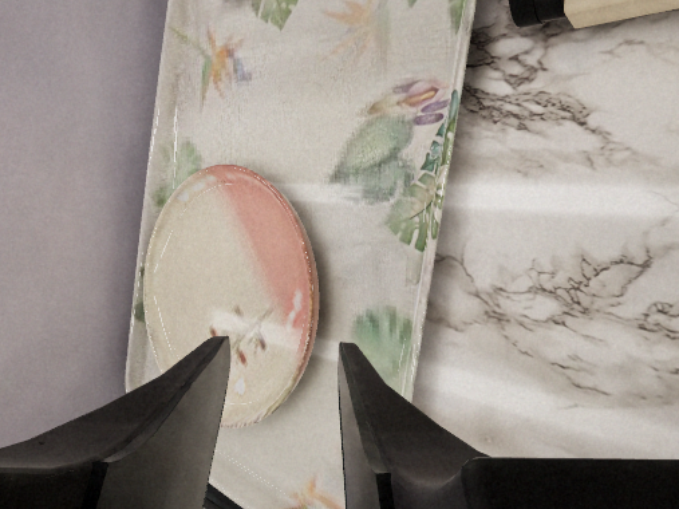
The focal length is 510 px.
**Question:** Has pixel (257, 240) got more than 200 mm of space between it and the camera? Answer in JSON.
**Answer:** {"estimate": true}

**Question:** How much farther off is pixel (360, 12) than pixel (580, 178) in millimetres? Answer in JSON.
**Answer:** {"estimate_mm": 79}

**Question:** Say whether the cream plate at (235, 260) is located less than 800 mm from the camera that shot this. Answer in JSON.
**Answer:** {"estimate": true}

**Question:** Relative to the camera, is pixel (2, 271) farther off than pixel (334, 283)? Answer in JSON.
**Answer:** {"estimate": true}

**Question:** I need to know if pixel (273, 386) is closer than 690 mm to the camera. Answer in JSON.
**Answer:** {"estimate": true}

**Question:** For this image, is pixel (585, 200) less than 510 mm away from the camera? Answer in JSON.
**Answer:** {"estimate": true}

